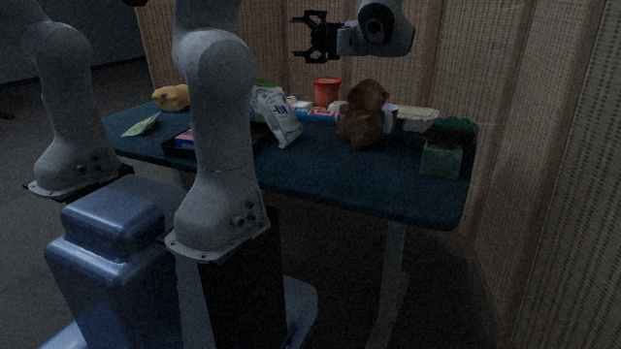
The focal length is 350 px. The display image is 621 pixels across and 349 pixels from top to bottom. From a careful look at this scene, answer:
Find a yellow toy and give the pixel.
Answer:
(175, 99)

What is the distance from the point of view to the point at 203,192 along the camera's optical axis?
667mm

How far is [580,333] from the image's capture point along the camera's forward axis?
927 millimetres

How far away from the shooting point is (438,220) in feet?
2.454

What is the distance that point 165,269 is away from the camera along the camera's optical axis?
780mm

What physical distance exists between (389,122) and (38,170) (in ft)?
3.146

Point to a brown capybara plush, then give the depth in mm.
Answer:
(367,117), 1020 mm

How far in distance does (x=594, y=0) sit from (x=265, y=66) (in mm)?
1738

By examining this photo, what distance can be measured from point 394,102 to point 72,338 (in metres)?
1.732

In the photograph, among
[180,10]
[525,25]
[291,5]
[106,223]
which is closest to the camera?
[180,10]

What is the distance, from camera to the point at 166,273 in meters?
0.785

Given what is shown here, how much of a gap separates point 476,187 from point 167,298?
138.5 centimetres

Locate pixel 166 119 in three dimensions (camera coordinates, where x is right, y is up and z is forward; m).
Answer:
(-0.569, 0.216, 1.372)

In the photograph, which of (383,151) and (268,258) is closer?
(268,258)

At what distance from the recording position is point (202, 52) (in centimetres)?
50.2

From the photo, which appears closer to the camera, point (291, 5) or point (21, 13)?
point (21, 13)

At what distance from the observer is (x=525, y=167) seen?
46.48 inches

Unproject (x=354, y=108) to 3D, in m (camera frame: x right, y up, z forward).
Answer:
(0.134, 0.202, 1.055)

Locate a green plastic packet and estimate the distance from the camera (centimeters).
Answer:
(144, 127), 121.8 centimeters

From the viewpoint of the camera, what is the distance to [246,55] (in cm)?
52.4
